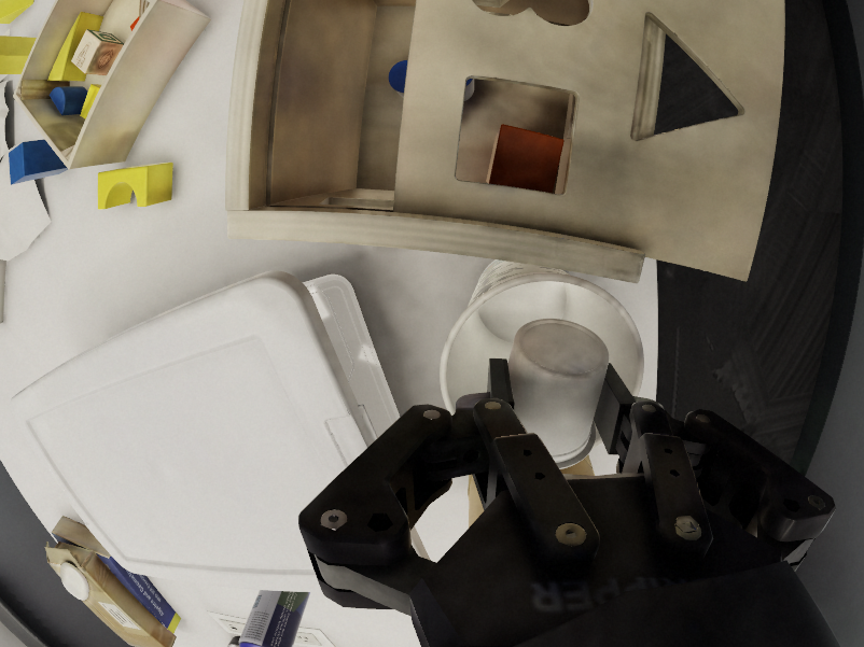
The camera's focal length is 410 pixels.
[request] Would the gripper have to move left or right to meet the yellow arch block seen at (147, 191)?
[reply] I'm going with left.
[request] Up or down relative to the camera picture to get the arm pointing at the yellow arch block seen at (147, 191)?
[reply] Camera frame says up.
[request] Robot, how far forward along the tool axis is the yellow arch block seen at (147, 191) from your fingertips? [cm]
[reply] 7.8cm.
